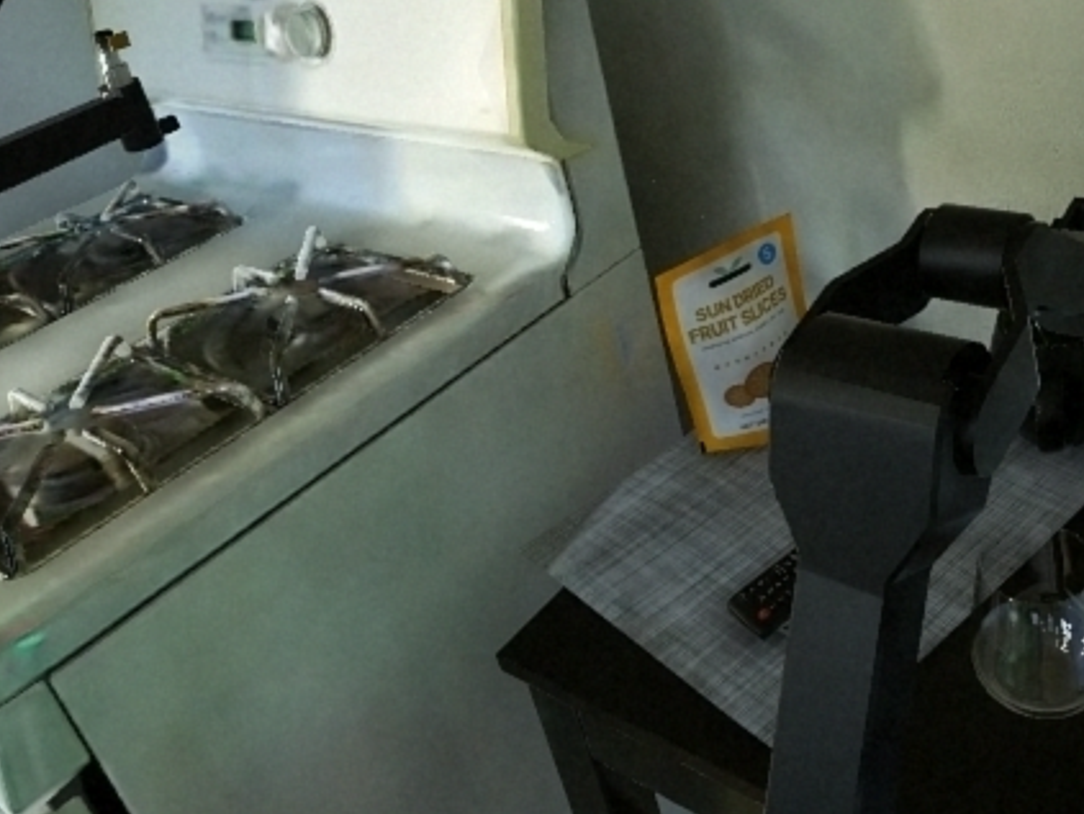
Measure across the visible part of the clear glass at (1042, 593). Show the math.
Actual size ≈ 11.6 cm
Opposite edges: (1042, 523), (1042, 718)
Size in pixels = 718 - 523 = 195 px
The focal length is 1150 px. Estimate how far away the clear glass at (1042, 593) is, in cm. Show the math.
Depth = focal length · actual size / size in pixels = 1150 · 11.6 / 195 = 68.4 cm
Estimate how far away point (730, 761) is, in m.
0.74
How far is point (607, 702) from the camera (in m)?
0.80
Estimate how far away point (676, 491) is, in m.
0.99
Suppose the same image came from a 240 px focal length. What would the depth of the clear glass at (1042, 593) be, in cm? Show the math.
Depth = focal length · actual size / size in pixels = 240 · 11.6 / 195 = 14.3 cm
